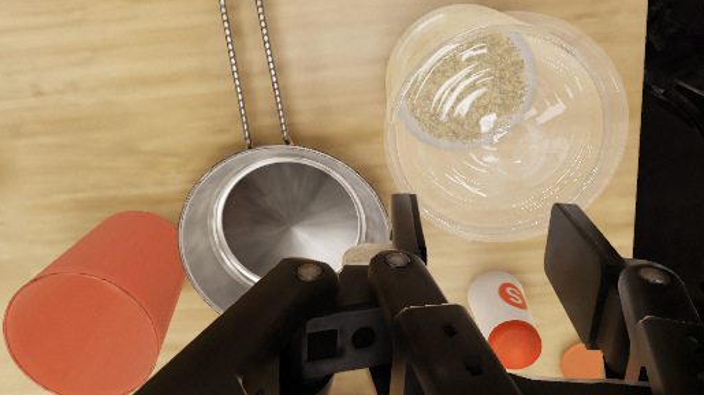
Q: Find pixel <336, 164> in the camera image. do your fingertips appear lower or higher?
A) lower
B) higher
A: A
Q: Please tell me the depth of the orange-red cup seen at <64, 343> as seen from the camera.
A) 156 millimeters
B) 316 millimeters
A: B
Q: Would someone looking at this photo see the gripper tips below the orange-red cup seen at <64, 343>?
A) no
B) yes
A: A
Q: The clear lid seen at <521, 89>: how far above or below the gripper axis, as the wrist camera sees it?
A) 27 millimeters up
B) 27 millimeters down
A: A
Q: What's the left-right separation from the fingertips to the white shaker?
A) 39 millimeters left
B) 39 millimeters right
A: B
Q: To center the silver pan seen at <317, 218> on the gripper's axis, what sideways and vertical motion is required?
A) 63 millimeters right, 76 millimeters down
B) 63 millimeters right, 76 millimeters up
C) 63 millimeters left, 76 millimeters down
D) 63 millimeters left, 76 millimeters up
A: C
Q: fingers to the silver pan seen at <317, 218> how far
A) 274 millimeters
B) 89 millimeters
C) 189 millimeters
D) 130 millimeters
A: C
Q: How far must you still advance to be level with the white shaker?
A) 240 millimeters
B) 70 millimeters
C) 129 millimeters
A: C
